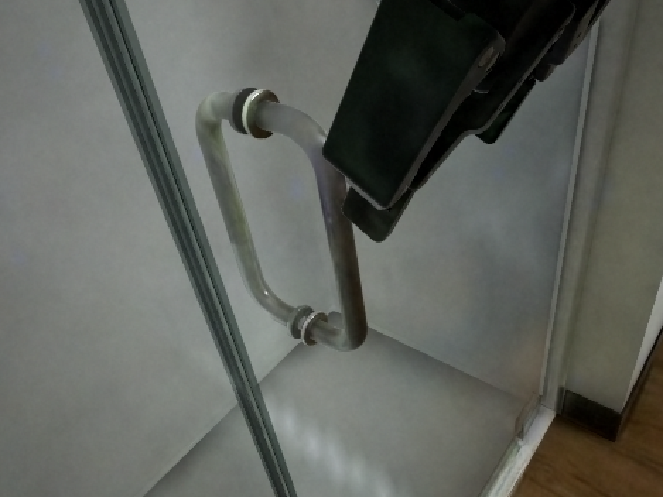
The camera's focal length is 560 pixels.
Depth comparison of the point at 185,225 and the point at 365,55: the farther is the point at 185,225.
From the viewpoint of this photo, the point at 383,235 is 21.5 cm away.
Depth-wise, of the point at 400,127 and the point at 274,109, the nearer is the point at 400,127.
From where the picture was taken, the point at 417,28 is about 13.3 cm away.
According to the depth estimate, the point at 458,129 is 17.5 cm from the camera.
